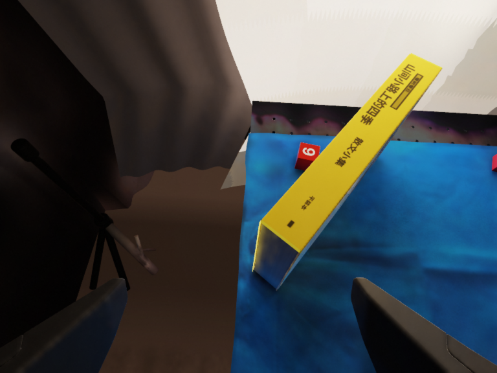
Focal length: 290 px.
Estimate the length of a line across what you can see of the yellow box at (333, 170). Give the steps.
Actual size ~ 30.0 cm
Opposite edges: (256, 271), (420, 57)
Apparent size = sqrt((420 - 256)**2 + (271 - 57)**2) = 270 px
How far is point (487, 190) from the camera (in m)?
0.436
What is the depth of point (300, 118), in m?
0.501
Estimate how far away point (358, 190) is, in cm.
43.1
